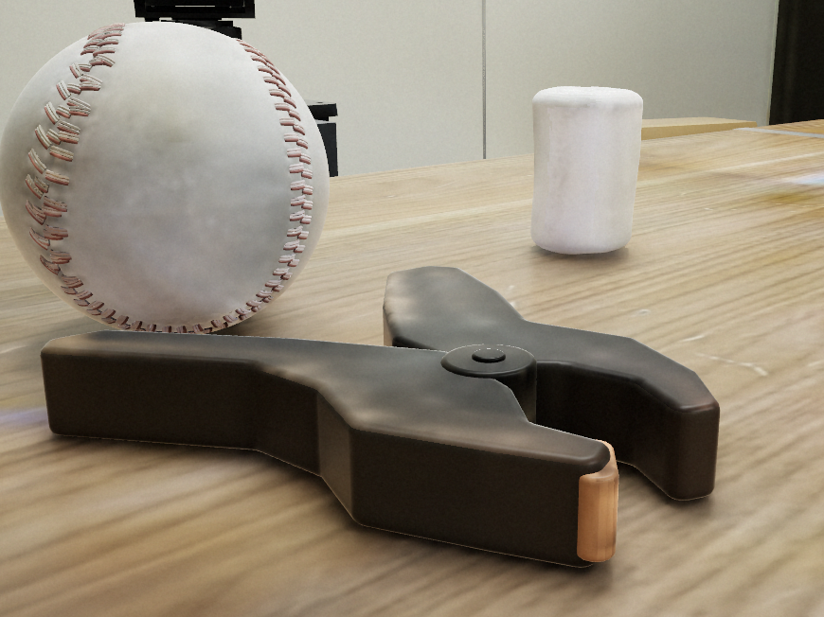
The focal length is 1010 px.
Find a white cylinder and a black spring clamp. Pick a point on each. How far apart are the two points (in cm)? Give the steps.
White cylinder: at (571, 215), depth ≈ 32.4 cm
Black spring clamp: at (411, 430), depth ≈ 14.7 cm
Gap in the image plane ≈ 5.7 cm
Depth gap = 32.4 − 14.7 = 17.7 cm
Distance = √(gap in the image plane² + depth gap²) = √(5.7² + 17.7²) = 18.6 cm
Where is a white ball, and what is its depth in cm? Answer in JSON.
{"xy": [130, 178], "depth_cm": 20.2}
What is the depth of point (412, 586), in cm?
13.9
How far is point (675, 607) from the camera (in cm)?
13.5
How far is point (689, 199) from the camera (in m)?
0.440
